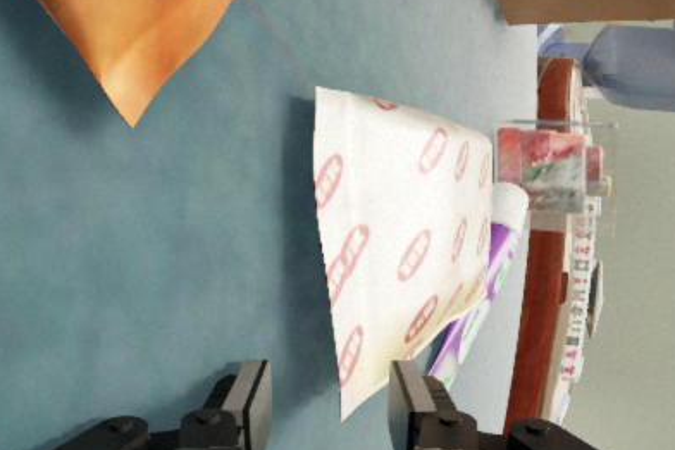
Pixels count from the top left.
With depth held fixed, what translation aligns the gripper with point (371, 180)? (Unit: cm) Reply in plain English.

The planar move that aligns the end effector with point (371, 180) is 1.3 cm to the right and 6.0 cm up.

How much approach distance remains between the fingertips and the clear plastic box at (575, 169)? (Unit: cm) Reply in plain English.

The forward offset of the clear plastic box at (575, 169) from the gripper's fingertips along the gripper's axis is 24.3 cm.

For the next grasp on the clear plastic box at (575, 169), shift left or shift right? Reply in plain English.

In this image, the clear plastic box at (575, 169) sits on the gripper's right.

In gripper-forward terms, how far away is point (371, 180) from the tips? (Unit: cm) Reply in plain English.

The forward offset of point (371, 180) from the gripper's fingertips along the gripper's axis is 4.1 cm.

How do I reposition the tool tip sideways and up or down so it's aimed at point (364, 316)? (Unit: cm) Reply in plain English.

The lateral and vertical move bringing the gripper in line with point (364, 316) is 1.1 cm to the right and 1.5 cm up.

Would the gripper still be short of point (364, 316) after advancing 1.5 cm in the direction it points? True or false?

true

